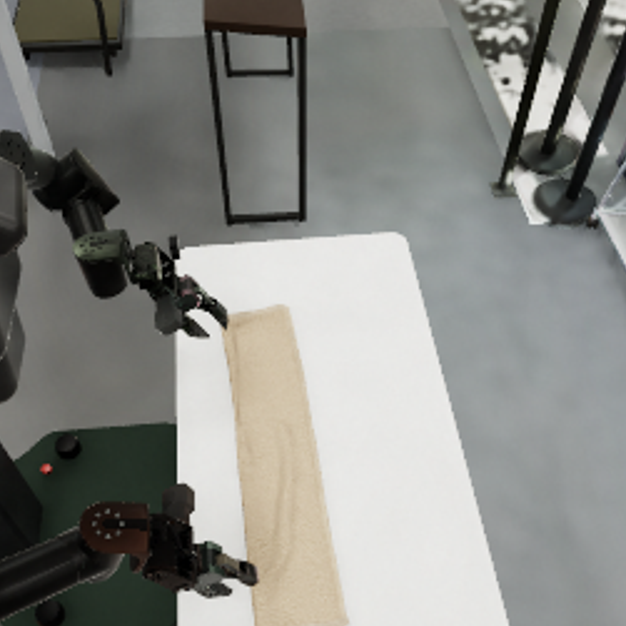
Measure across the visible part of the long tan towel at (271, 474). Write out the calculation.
Real size ≈ 16.7 cm
Edge pixels: (239, 480), (320, 466)
Apparent size = √((320 - 239)² + (480 - 466)²) = 82 px
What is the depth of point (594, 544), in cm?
229.4
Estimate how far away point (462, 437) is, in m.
2.512
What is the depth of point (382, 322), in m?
1.753
